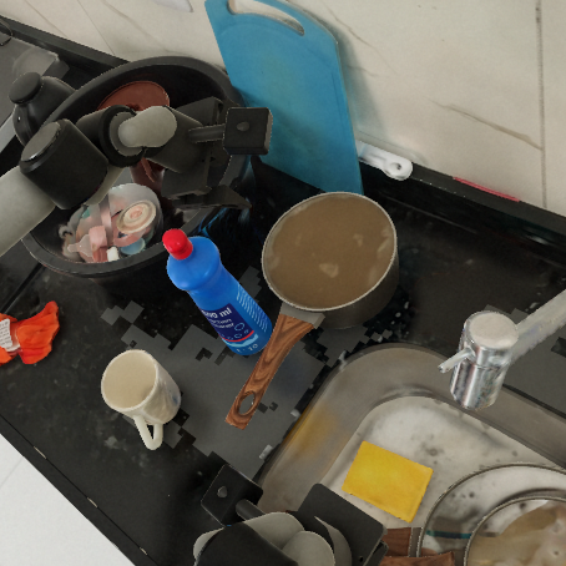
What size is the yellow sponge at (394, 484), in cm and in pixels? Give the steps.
Actual span ≈ 10.3 cm
Endpoints: (351, 466), (422, 496)
Span in pixels = √((422 - 351)² + (496 - 466)²) = 77 px
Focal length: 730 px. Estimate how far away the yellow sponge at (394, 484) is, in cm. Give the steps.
Depth = focal length · actual span / span in pixels = 730 · 10.3 / 77 = 97.6 cm
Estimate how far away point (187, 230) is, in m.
0.967
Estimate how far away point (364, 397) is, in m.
1.053
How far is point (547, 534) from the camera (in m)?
0.878
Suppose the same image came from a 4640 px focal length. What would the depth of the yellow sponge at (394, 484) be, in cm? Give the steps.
Depth = focal length · actual span / span in pixels = 4640 · 10.3 / 77 = 620.7 cm
